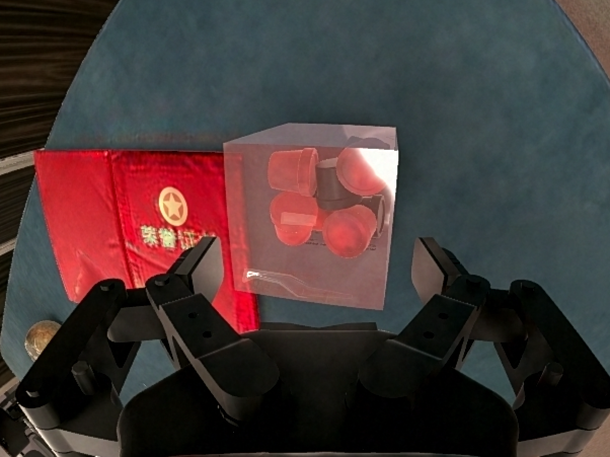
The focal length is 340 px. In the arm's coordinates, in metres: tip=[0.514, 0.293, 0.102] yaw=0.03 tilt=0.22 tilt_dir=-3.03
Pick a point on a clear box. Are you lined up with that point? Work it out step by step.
Clear box: pixel (305, 177)
Going straight down, the gripper lands at: (322, 241)
Error right in the picture: about -0.009 m
Error up in the picture: about 0.031 m
Picture right, in the arm's axes = (cos(yaw), sin(yaw)) = (cos(0.03), sin(0.03)) = (1.000, 0.030)
Picture up, in the arm's axes = (-sin(yaw), cos(yaw)) = (-0.030, 1.000)
Move = error right * picture right + error up * picture up = -0.009 * (1.000, 0.030) + 0.031 * (-0.030, 1.000) = (-0.010, 0.031) m
Target = tip + move = (0.514, 0.293) + (-0.010, 0.031) = (0.504, 0.324) m
Distance to move = sqrt((-0.010)^2 + 0.031^2) = 0.033 m
Lined up (within 0.02 m)? 0.033 >= 0.02, so no
